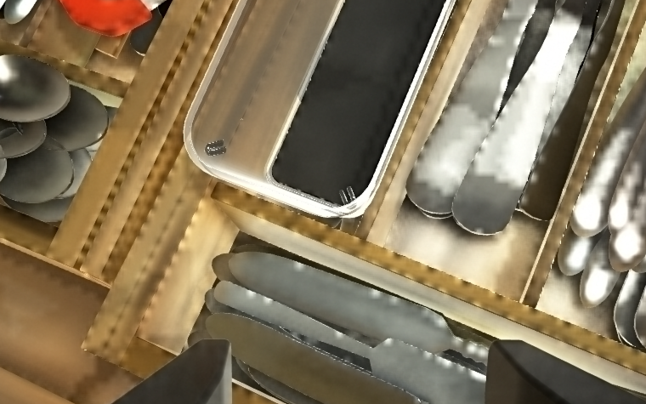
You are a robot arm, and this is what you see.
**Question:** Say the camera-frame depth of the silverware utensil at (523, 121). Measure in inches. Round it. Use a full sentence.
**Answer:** The camera's distance to the silverware utensil at (523, 121) comes out to 14 inches.

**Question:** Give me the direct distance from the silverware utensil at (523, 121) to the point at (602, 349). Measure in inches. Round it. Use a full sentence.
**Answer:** Taking depth into account, the silverware utensil at (523, 121) and the point at (602, 349) are 4 inches apart.

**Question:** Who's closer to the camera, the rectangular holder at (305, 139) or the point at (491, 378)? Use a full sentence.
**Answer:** Out of the rectangular holder at (305, 139) and the point at (491, 378), closest to the camera is the point at (491, 378).

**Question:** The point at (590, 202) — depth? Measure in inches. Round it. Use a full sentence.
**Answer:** The point at (590, 202) lies at roughly 13 inches from the camera.

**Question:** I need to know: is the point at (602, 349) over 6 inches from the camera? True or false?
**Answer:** true

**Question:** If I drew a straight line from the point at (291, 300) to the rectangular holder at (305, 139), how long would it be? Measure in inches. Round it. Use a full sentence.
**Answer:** From the point at (291, 300) to the rectangular holder at (305, 139) it is 3 inches.

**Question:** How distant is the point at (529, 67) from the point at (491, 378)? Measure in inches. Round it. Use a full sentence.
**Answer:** From the point at (491, 378) to the point at (529, 67) it is 11 inches.

